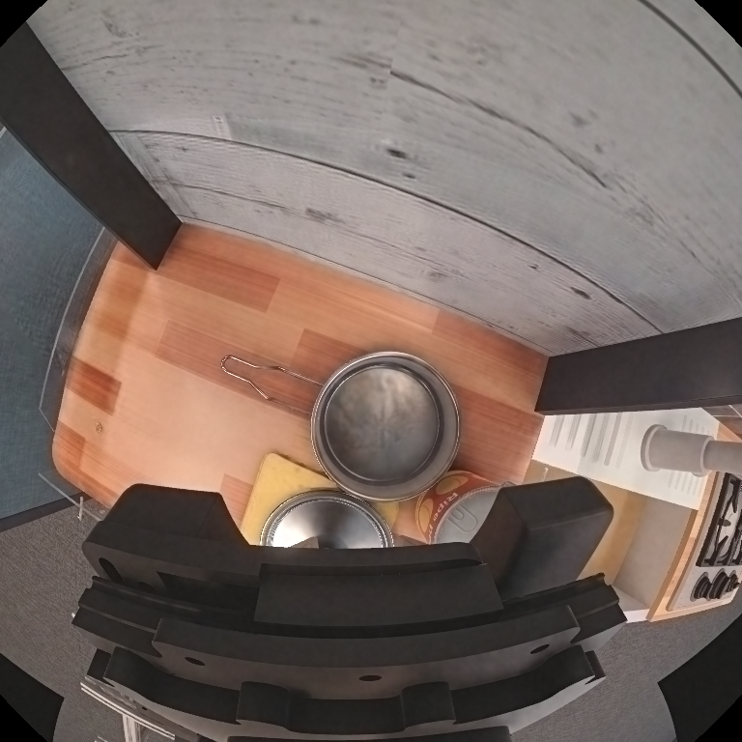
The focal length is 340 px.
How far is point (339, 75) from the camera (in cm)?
7.2
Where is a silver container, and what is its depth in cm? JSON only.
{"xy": [406, 438], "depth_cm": 23.4}
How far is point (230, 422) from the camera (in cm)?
22.3
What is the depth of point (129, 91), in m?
0.083
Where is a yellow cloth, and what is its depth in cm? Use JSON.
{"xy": [293, 476], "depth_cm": 22.1}
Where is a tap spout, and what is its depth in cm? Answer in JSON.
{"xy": [730, 463], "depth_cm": 15.4}
